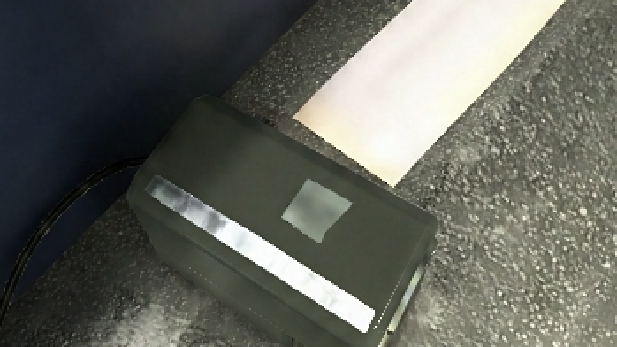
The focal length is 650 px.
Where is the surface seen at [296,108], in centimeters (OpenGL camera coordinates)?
(-0.9, 4.6, -46.7)

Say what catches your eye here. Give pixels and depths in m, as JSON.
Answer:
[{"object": "black pencil sharpener", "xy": [221, 195], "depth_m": 0.330}, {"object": "black power cord", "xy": [23, 259], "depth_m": 0.367}, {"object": "flat strip", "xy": [472, 20], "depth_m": 0.494}]

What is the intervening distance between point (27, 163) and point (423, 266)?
214 millimetres

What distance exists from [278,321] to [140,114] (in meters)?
0.157

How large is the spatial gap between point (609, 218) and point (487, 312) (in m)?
0.102

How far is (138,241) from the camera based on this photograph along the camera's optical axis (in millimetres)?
425

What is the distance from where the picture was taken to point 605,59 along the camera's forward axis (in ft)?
1.566

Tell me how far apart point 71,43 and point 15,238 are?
127 millimetres

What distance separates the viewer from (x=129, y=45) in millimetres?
357

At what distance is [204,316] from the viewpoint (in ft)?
1.320

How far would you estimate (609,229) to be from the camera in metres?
0.420

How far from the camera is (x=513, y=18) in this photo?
0.493 m

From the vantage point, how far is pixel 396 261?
0.312 meters

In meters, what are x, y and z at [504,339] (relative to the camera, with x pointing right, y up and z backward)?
(0.115, -0.098, -0.392)

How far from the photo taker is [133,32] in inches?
13.91
